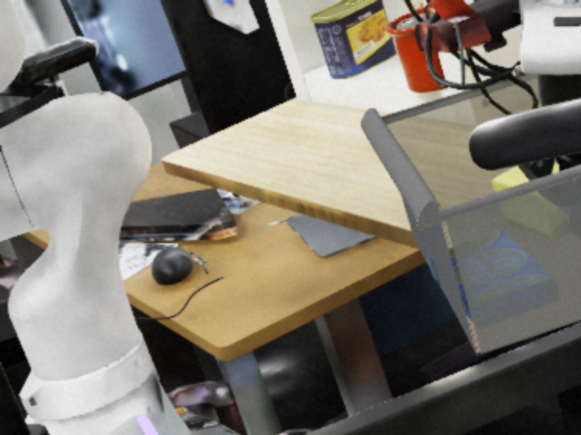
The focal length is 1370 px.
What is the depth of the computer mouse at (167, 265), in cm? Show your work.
Actual span ≈ 6.8 cm
Edge pixels: (151, 265), (193, 265)
Span in pixels = 193 - 151 = 42 px
Distance = focal length * actual span / span in pixels = 1370 * 6.8 / 42 = 221.8 cm
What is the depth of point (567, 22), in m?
0.962
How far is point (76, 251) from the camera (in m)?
1.274
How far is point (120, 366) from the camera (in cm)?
132.3
